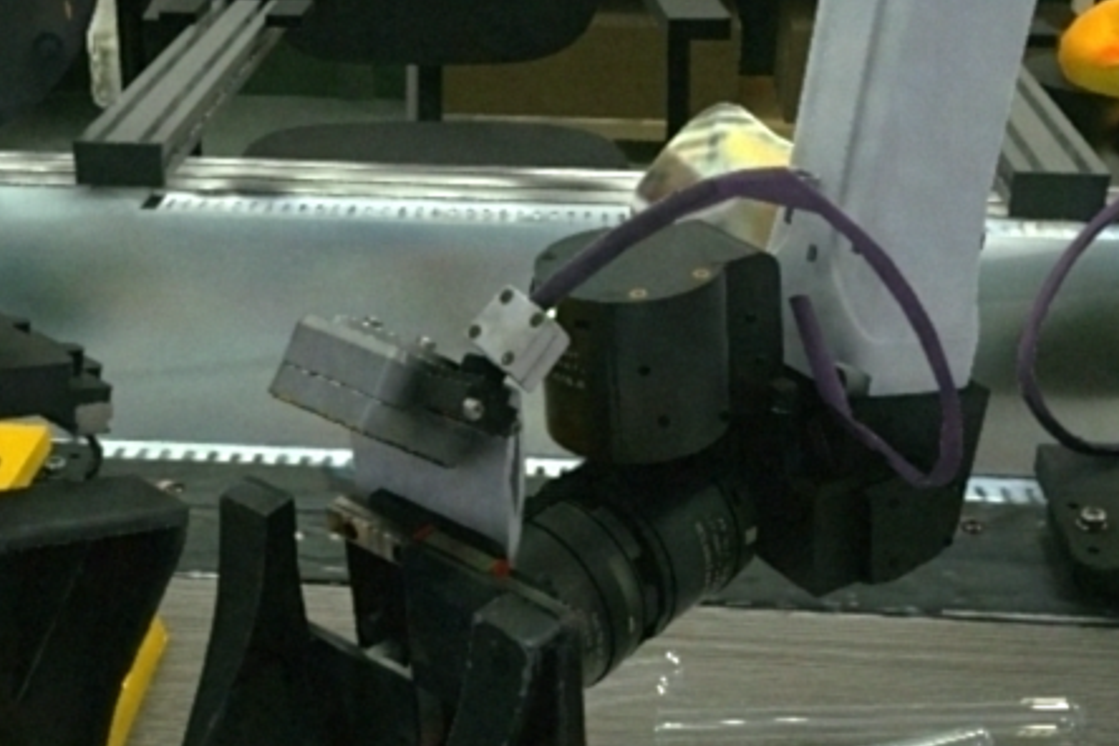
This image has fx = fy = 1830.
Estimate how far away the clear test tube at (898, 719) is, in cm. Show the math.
Physical size ≈ 15.2 cm
Endpoints: (655, 726), (1085, 715)
Apparent size = √((1085 − 655)² + (726 − 715)²) = 430 px
Distance from the camera = focal length × physical size ÷ apparent size = 1830 × 15.2 ÷ 430 = 64.7 cm
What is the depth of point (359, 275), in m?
1.08
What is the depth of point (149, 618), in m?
0.38
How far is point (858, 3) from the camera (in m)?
0.54
